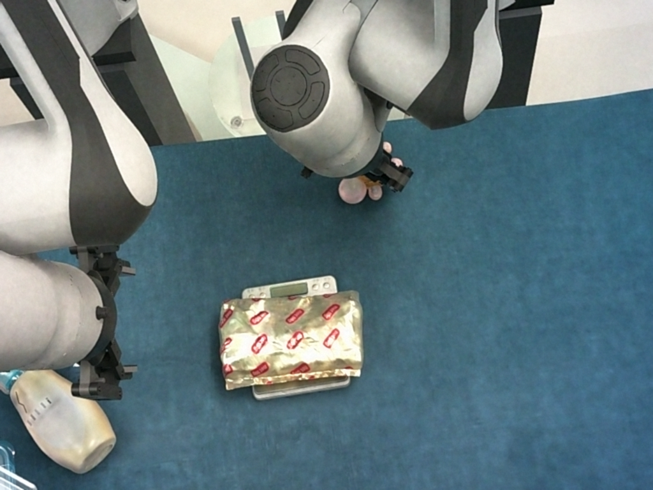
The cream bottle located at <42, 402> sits 46 inches from the camera.
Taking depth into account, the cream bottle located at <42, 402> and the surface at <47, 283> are 15 inches apart.
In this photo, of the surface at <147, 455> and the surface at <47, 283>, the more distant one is the surface at <147, 455>.
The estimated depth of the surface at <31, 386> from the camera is 46 inches.
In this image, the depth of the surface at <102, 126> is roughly 31 inches.
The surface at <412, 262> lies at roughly 49 inches from the camera.
